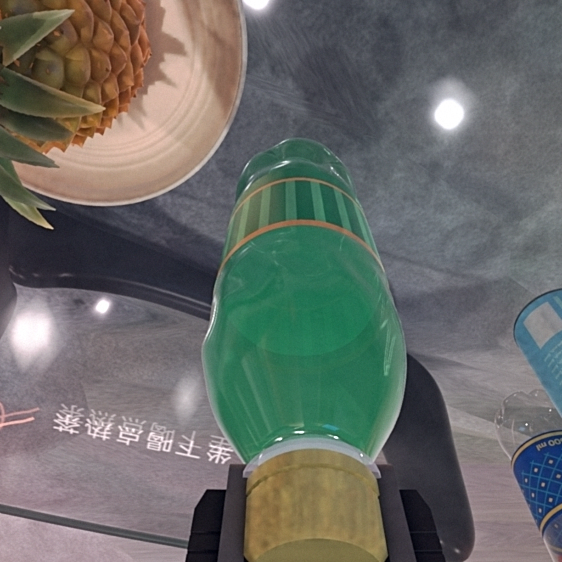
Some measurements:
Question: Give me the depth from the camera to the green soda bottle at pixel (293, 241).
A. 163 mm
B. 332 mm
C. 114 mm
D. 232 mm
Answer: A

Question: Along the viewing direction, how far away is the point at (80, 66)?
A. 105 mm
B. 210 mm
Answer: B

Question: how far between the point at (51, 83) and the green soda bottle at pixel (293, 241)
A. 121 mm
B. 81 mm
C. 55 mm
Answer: A

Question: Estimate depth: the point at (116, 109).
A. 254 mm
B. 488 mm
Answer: A

